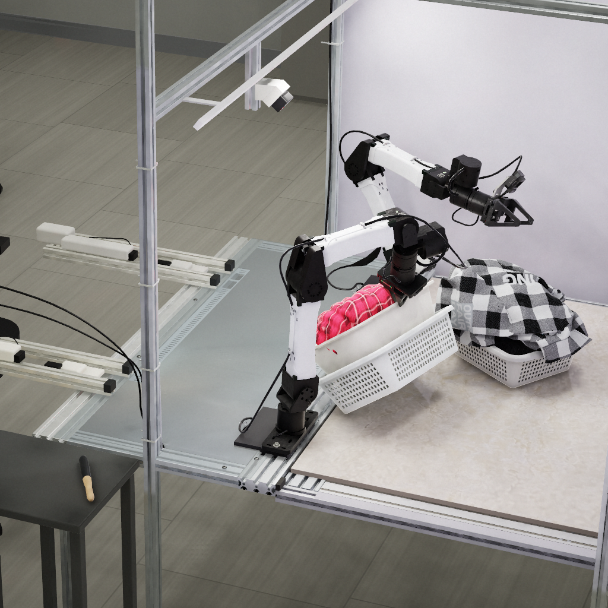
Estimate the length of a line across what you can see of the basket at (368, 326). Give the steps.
True size ≈ 30.6 cm
Edges: (323, 371), (433, 308)
Size in pixels = √((433 − 323)² + (371 − 308)²) = 127 px
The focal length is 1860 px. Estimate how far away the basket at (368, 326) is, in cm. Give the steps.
Distance from the camera = focal length × true size / size in pixels = 1860 × 30.6 / 127 = 448.2 cm
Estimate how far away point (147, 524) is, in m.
4.270
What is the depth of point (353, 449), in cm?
424.4
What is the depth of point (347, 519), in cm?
538.9
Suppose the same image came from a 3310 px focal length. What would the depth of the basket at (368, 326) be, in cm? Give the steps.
Distance from the camera = focal length × true size / size in pixels = 3310 × 30.6 / 127 = 797.5 cm
